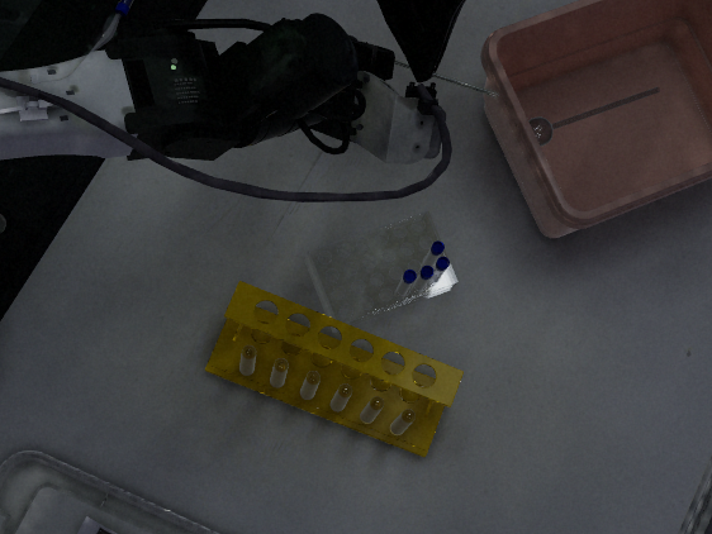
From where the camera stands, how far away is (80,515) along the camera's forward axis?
3.836ft

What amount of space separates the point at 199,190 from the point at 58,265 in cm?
15.7

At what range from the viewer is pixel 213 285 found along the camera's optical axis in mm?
1252

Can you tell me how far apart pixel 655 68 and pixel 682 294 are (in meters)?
0.26

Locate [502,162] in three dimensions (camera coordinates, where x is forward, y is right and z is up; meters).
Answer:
(1.320, 0.158, 0.113)

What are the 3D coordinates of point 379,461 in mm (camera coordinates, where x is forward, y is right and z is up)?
(1222, 23, -195)

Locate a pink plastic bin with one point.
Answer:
(701, 81)

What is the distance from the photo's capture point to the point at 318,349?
115.2 cm

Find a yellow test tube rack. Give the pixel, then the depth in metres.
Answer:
(298, 349), 1.240 metres

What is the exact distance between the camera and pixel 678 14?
1.33 metres

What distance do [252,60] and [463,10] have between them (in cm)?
53.7

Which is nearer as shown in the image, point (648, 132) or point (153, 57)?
point (153, 57)

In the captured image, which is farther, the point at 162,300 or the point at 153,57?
the point at 162,300

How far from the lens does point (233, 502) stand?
1.20 meters

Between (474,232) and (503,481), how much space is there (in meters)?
0.27

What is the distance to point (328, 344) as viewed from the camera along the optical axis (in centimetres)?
124.2

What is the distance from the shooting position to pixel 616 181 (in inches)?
52.19

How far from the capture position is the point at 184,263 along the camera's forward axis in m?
1.25
